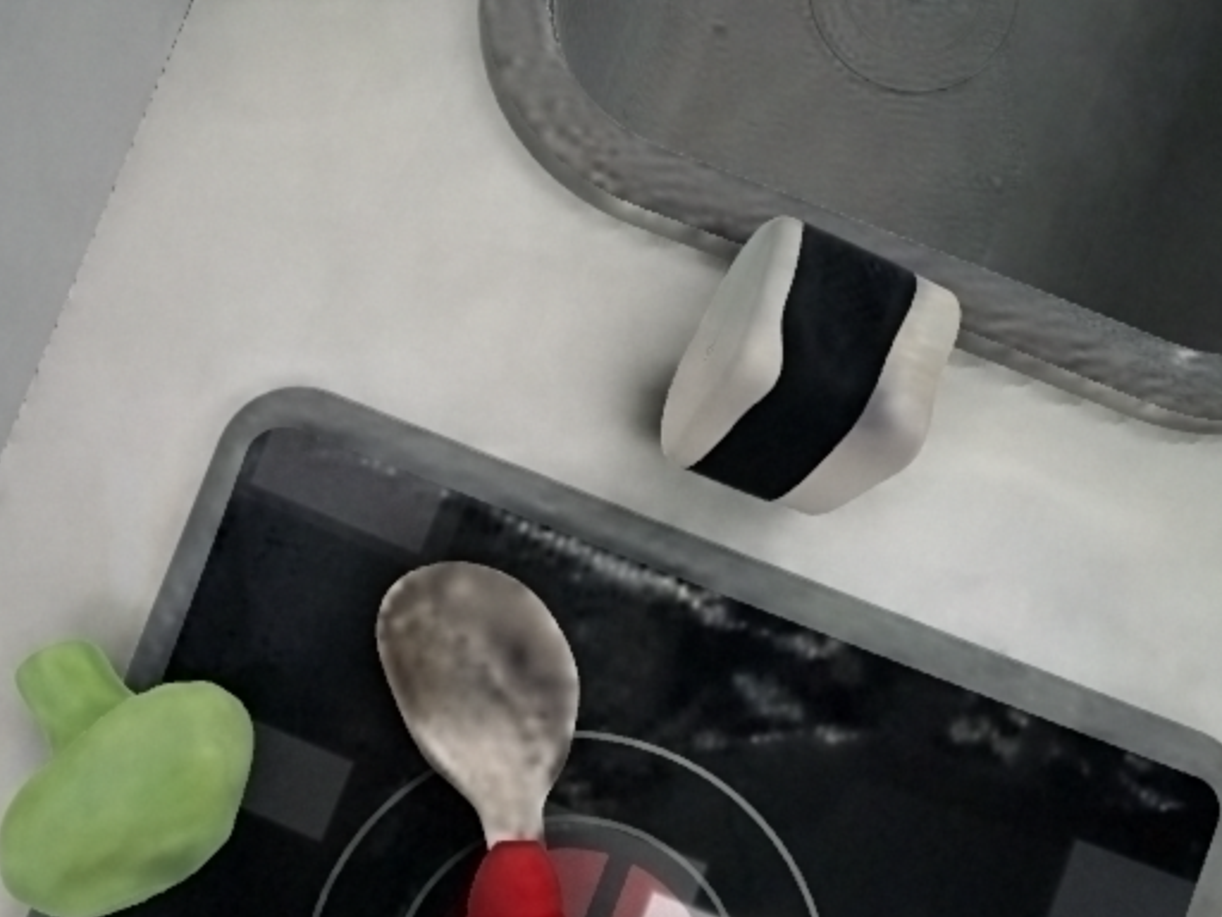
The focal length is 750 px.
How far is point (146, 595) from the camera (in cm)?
13.4
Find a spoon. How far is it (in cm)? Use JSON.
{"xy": [497, 691], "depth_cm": 13.0}
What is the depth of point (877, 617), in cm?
13.1
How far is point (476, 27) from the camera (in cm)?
13.8
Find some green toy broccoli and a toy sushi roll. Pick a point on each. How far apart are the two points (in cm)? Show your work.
Green toy broccoli: at (170, 755), depth ≈ 10.5 cm
Toy sushi roll: at (836, 383), depth ≈ 10.1 cm
Gap across the image ≈ 10.5 cm
Depth gap = 10.5 - 10.1 = 0.4 cm
Distance = √(gap across the image² + depth gap²) = √(10.5² + 0.4²) = 10.5 cm
